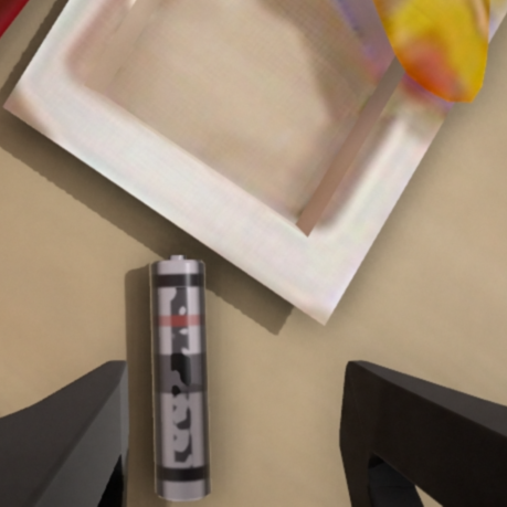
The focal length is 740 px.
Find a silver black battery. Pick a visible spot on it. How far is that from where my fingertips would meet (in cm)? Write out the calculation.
Where the fingertips would meet: pixel (235, 401), depth ≈ 10.8 cm
Silver black battery: pixel (185, 455), depth ≈ 13.2 cm
Forward = object depth - fingertip depth = 13.2 - 10.8 = 2.4 cm
Right of the fingertips ≈ -0.7 cm
Down from the fingertips ≈ 1.5 cm
Total distance = √(forward² + right² + down²) = √(2.4² + (-0.7)² + 1.5²) = 2.9 cm
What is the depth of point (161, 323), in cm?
13.5
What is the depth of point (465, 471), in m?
0.067
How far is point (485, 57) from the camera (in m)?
0.137
